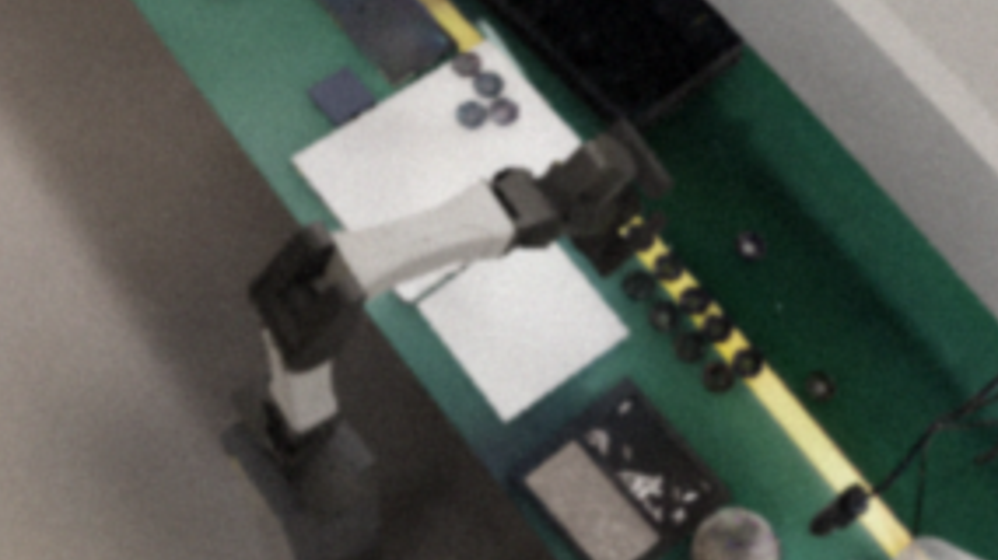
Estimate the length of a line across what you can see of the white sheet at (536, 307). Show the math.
Actual span: about 19.7 cm
Opposite edges: (462, 364), (580, 275)
Apparent span = sqrt((580 - 462)^2 + (364 - 275)^2) = 148 px
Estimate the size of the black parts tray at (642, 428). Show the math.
Actual span: about 20.3 cm
Opposite edges: (566, 423), (674, 548)
Apparent span = sqrt((674 - 566)^2 + (548 - 423)^2) = 165 px
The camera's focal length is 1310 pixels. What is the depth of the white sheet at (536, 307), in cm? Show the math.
Depth = focal length * actual span / apparent span = 1310 * 19.7 / 148 = 174.4 cm
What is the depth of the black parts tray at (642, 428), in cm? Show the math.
Depth = focal length * actual span / apparent span = 1310 * 20.3 / 165 = 161.2 cm
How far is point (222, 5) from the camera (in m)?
1.82
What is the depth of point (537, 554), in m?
2.32
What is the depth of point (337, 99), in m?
1.77
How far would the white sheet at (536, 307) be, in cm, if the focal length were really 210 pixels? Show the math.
Depth = focal length * actual span / apparent span = 210 * 19.7 / 148 = 28.0 cm
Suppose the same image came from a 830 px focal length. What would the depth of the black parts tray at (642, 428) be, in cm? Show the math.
Depth = focal length * actual span / apparent span = 830 * 20.3 / 165 = 102.1 cm
